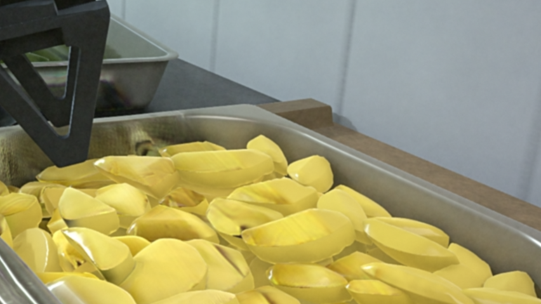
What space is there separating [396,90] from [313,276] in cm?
49.2

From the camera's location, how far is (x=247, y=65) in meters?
1.048

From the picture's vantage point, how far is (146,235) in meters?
0.419

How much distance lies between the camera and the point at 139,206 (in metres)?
0.443

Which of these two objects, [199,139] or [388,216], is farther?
[199,139]

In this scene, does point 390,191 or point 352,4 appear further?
point 352,4

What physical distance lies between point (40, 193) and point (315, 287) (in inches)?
7.18

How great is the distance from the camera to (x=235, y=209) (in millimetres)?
449

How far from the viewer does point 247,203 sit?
46.9 centimetres

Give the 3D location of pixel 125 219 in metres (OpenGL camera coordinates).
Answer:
(-0.079, -0.037, -0.436)

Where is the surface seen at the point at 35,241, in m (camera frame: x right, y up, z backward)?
(-0.119, -0.045, -0.402)

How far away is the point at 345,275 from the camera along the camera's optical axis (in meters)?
0.411

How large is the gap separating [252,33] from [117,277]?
710 mm

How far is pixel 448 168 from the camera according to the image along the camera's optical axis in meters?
0.816

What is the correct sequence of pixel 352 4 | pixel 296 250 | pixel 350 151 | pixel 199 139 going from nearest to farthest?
1. pixel 296 250
2. pixel 350 151
3. pixel 199 139
4. pixel 352 4

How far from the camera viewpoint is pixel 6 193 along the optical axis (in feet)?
1.499

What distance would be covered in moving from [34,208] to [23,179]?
68 millimetres

